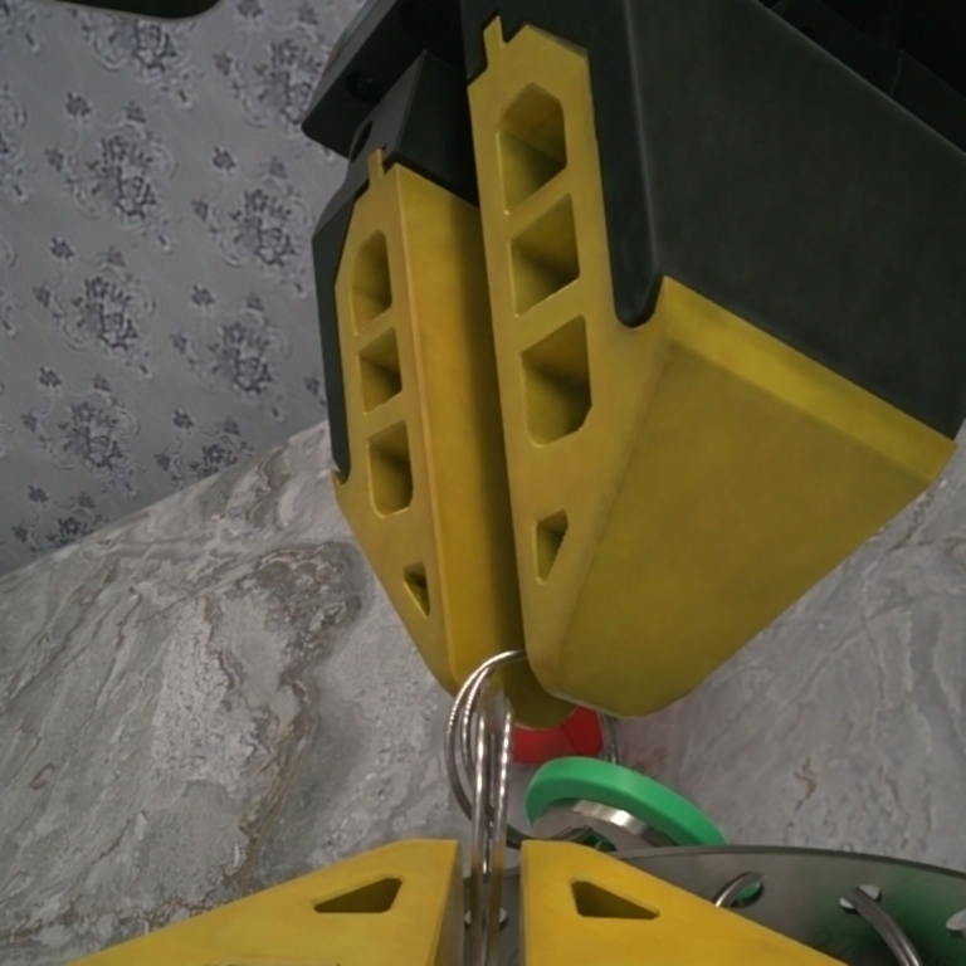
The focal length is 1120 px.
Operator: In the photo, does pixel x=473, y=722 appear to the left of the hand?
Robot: yes
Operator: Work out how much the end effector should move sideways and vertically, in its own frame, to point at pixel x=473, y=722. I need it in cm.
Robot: left by 1.4 centimetres, down by 16.0 centimetres
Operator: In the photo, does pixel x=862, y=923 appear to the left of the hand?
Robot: no
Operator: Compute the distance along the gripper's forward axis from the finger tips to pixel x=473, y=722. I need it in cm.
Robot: 22.3 centimetres
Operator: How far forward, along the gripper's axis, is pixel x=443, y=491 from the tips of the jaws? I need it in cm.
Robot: 3.8 centimetres
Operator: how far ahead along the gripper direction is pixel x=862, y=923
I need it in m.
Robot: 0.006 metres
